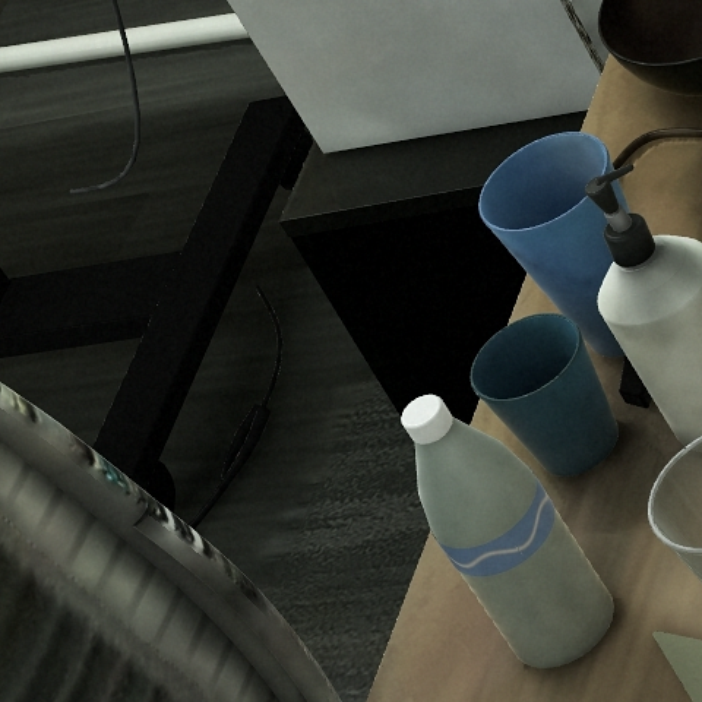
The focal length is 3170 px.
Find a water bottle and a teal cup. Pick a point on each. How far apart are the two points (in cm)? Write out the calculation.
Water bottle: pixel (555, 614), depth: about 183.2 cm
Teal cup: pixel (533, 388), depth: about 199.3 cm
Difference in the image plane: about 12.9 cm
Depth difference = 199.3 - 183.2 = 16.1 cm
Straight-line distance = sqrt(difference in the image plane^2 + depth difference^2) = sqrt(12.9^2 + 16.1^2) = 20.6 cm
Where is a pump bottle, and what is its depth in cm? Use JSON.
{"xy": [679, 344], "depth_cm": 186.7}
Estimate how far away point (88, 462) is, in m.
1.853
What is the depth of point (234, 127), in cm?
386.3
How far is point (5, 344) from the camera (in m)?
3.549
